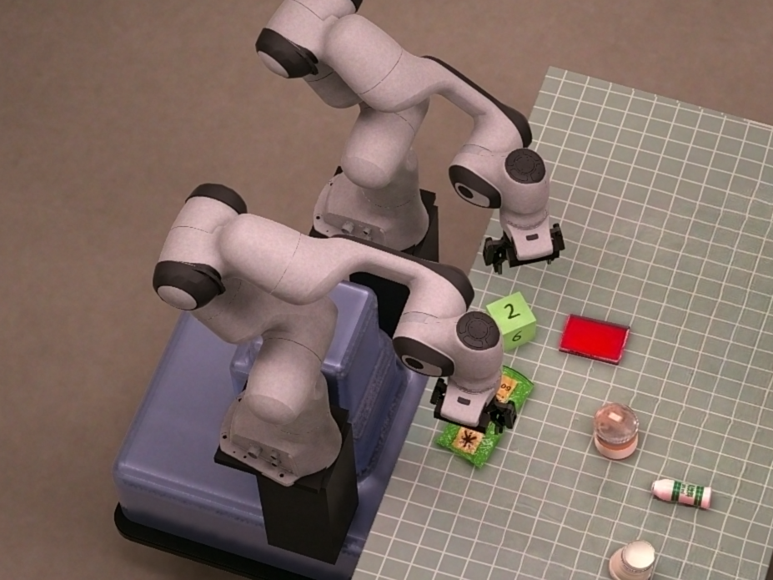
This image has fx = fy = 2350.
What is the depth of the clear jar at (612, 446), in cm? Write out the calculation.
Physical size: about 7.4 cm
Edges: (596, 447), (636, 446)
Apparent size = sqrt((636 - 596)^2 + (447 - 446)^2) = 40 px
Depth = focal length * physical size / apparent size = 2350 * 7.4 / 40 = 434.8 cm
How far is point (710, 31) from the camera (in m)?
5.695
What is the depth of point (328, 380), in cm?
440.2
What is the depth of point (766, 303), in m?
4.472
